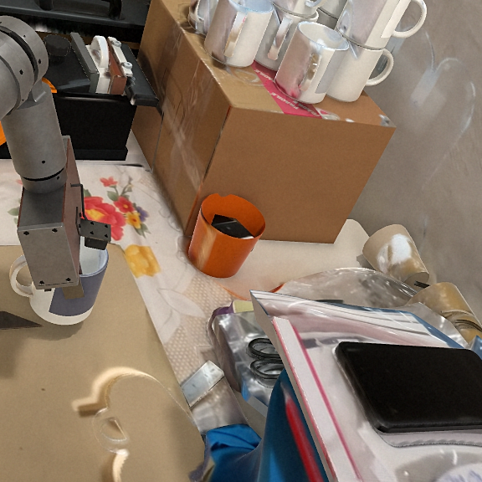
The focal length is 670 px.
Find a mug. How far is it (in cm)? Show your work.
Location: (232, 23)
Endpoints: (211, 20), (262, 37)
Apparent span = sqrt((262 - 211)^2 + (37 - 20)^2) = 54 px
Real span ≈ 8.0 cm
Depth = focal length * real span / apparent span = 670 * 8.0 / 54 = 99.3 cm
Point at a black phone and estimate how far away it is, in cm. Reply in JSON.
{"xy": [382, 378], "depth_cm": 62.5}
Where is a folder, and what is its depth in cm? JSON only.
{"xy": [332, 451], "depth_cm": 55.7}
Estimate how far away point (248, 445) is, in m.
0.812
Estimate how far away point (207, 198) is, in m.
1.035
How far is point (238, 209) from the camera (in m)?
1.067
